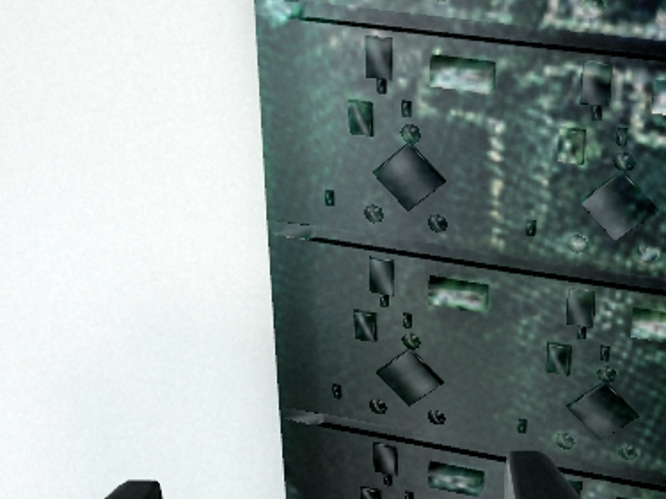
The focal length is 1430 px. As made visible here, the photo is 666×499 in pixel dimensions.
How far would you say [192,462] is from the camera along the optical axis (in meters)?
0.180

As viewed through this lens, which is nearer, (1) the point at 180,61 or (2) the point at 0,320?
(1) the point at 180,61

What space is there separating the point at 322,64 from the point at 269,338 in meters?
0.040

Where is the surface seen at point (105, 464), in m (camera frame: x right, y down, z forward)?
(-0.029, 0.028, 0.187)

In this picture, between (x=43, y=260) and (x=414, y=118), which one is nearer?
(x=414, y=118)

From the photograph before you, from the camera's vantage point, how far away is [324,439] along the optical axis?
6.29 inches

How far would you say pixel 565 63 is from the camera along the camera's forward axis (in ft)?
0.420

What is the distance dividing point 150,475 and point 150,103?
0.053m

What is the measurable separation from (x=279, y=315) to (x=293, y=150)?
20mm

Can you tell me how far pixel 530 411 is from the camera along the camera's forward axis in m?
0.148

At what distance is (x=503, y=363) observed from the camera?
146mm

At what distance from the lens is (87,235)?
0.554 feet

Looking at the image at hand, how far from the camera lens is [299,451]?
6.38 inches

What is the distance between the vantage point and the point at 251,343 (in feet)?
0.546

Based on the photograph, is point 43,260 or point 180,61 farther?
point 43,260

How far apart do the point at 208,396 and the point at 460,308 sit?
0.141 ft

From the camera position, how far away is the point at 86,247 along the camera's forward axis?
17.0 cm

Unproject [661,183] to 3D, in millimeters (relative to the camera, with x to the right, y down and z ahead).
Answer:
(30, -6, 130)

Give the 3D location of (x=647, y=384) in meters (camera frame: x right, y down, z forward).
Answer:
(0.031, 0.013, 0.141)

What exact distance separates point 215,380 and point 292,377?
1.8cm
